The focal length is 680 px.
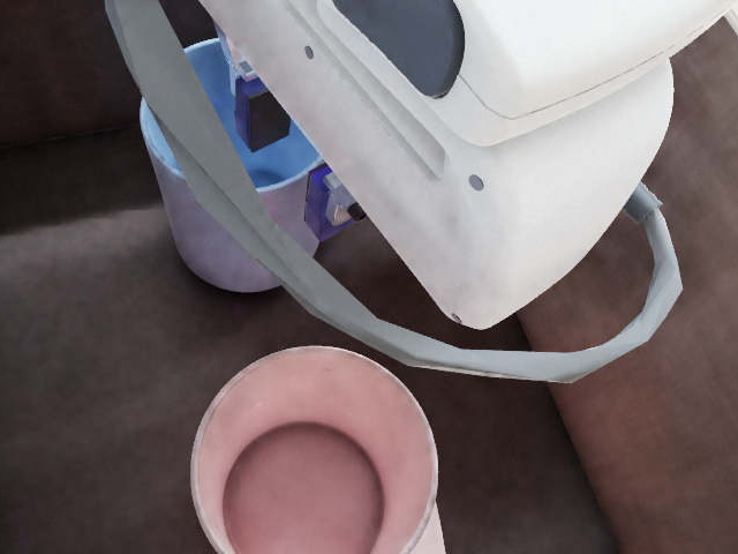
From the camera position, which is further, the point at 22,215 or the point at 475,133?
the point at 22,215

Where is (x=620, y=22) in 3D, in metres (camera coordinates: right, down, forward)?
(0.037, -0.038, 0.102)

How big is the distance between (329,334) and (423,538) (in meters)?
0.147

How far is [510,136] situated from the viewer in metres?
0.109

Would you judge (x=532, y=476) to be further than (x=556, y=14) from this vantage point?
Yes

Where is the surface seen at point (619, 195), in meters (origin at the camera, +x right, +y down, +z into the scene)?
(0.055, -0.018, 0.151)

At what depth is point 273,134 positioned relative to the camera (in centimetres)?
26.9

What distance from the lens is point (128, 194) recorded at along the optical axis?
0.369m

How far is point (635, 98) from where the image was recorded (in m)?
0.133

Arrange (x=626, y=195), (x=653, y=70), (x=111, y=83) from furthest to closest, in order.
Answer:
(x=111, y=83) > (x=626, y=195) > (x=653, y=70)

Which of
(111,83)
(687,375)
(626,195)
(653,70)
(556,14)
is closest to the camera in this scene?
(556,14)

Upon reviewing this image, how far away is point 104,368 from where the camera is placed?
1.072ft

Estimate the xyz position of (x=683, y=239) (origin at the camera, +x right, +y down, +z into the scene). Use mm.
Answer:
(106, -13, 234)

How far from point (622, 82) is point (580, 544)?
266 millimetres

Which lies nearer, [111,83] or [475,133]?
[475,133]

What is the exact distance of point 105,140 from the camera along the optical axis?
382 millimetres

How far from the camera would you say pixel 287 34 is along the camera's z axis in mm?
174

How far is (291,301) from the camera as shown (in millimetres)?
354

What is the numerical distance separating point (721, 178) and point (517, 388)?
16.6cm

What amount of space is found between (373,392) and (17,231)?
21.8 cm

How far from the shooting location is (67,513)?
0.976ft

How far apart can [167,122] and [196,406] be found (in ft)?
0.722

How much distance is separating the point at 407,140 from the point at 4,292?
0.265 m
